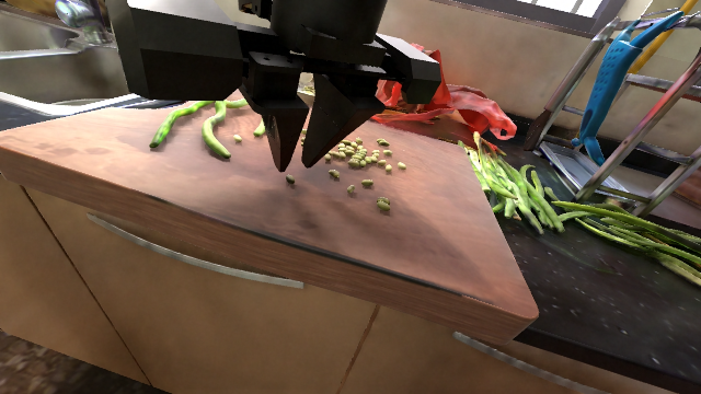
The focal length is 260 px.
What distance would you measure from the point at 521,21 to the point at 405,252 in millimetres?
594

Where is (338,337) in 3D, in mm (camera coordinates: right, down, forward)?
(-13, 164, 301)

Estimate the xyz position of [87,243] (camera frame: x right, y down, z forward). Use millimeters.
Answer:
(-316, 56, 310)

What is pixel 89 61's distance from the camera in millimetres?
568

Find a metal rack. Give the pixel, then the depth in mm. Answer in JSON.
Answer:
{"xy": [669, 201], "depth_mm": 398}

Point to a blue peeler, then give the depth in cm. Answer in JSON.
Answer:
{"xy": [596, 115], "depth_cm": 33.9}

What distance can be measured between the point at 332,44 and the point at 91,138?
0.738 ft

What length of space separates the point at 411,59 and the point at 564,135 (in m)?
0.633

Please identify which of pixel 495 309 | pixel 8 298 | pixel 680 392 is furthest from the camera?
pixel 8 298

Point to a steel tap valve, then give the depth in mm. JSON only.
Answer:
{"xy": [71, 16], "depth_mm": 516}

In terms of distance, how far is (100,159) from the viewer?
0.634ft

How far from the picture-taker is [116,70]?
1.961 ft

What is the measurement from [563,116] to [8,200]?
0.942 meters

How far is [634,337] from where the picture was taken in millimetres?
201

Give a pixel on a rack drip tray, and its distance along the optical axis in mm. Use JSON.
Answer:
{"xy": [573, 163], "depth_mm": 468}

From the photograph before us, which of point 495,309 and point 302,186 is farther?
point 302,186

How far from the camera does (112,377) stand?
2.257 ft

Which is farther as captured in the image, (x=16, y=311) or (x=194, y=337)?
(x=16, y=311)

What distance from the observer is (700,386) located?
0.181 meters

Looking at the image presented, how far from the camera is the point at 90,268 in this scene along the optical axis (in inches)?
13.56

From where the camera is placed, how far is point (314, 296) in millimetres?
267

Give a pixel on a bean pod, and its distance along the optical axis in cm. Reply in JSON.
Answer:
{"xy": [209, 135], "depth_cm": 23.8}
